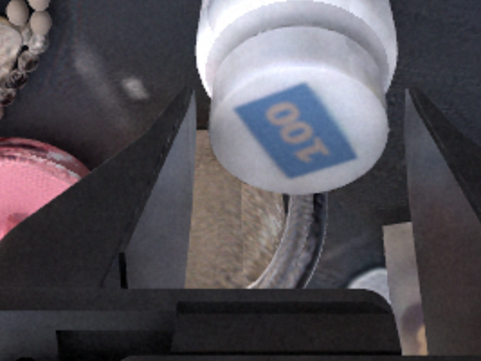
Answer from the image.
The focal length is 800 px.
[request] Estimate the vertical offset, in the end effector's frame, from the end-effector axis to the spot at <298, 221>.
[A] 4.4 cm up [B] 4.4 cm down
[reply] B
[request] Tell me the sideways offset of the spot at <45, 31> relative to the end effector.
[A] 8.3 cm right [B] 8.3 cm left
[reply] B
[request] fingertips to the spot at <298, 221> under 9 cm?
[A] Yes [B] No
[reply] A
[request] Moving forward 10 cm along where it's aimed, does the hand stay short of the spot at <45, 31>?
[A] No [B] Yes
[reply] A
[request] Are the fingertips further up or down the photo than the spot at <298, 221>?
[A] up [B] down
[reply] A
